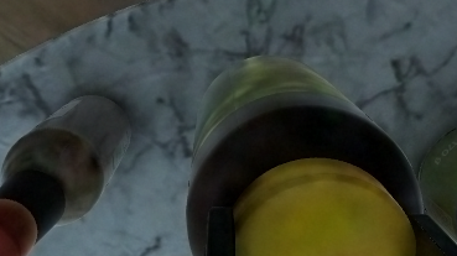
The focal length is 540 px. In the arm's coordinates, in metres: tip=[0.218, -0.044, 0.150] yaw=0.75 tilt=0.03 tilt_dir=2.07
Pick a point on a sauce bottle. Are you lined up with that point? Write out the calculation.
Sauce bottle: pixel (56, 179)
Spot straight below the gripper: (265, 126)
Offset right in the image ≈ -0.097 m
Offset up in the image ≈ -0.009 m
Image right, in the arm's axes = (cos(yaw), sin(yaw)) = (cos(0.75), sin(0.75)) = (0.732, 0.682)
Image up, in the arm's axes = (-sin(yaw), cos(yaw)) = (-0.682, 0.732)
Move = offset right · image right + offset up · image up = -0.097 · (0.732, 0.682) + (-0.009) · (-0.682, 0.732) = (-0.065, -0.073) m
Target = tip + move = (0.218, -0.044) + (-0.065, -0.073) = (0.153, -0.117) m
Distance to move = √((-0.065)² + (-0.073)²) = 0.098 m
Lined up (within 0.02 m)? 0.098 ≥ 0.02, so no
